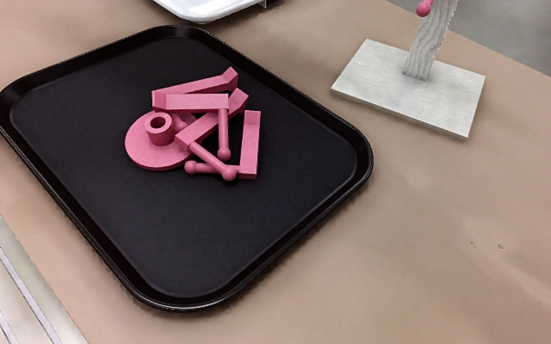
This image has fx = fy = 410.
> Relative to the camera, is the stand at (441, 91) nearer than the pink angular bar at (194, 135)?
no
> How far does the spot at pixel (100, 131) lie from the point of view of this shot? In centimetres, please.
42
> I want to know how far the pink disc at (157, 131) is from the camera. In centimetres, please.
38
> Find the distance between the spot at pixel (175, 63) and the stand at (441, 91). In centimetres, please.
32
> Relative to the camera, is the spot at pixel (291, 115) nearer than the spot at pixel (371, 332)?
no
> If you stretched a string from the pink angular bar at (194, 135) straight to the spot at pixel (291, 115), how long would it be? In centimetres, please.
12
